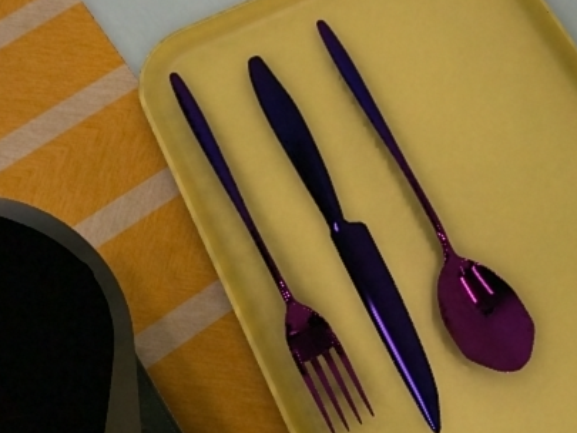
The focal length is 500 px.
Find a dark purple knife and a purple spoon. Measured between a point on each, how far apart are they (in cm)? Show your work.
Dark purple knife: pixel (386, 305), depth ≈ 24.4 cm
Purple spoon: pixel (493, 312), depth ≈ 24.1 cm
Gap across the image ≈ 5.2 cm
Depth gap = 24.4 − 24.1 = 0.3 cm
Straight-line distance = √(gap across the image² + depth gap²) = √(5.2² + 0.3²) = 5.2 cm
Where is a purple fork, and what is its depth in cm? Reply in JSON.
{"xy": [318, 341], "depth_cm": 24.0}
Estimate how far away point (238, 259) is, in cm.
25.2
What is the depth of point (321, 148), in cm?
26.6
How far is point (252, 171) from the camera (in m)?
0.26
